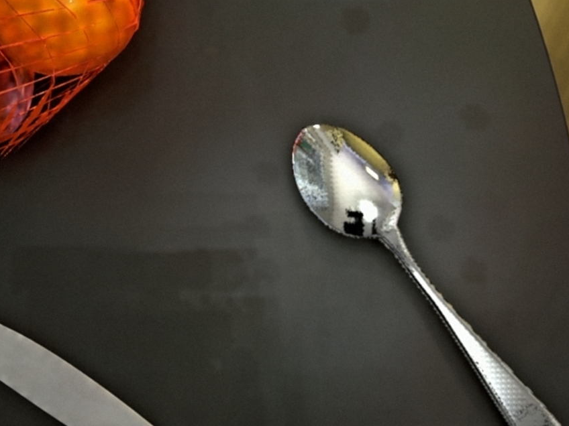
**Question:** Looking at this photo, what's the depth of pixel (47, 242), in metres?
**Answer:** It's 0.192 m away.

**Question:** The spoon at (325, 165) is how far from the camera, in metres?
**Answer:** Somewhere near 0.195 m.

**Question:** What is the direct line distance between the spoon at (325, 165) and pixel (231, 291), in metres?
**Answer:** I get 0.058 m.

**Question:** From this vantage point, how far off is pixel (130, 94), in metres?
**Answer:** Its depth is about 0.205 m.

**Question:** Would you say pixel (66, 41) is behind pixel (231, 291), depth-wise, from the camera's view? Yes or no?
**Answer:** no

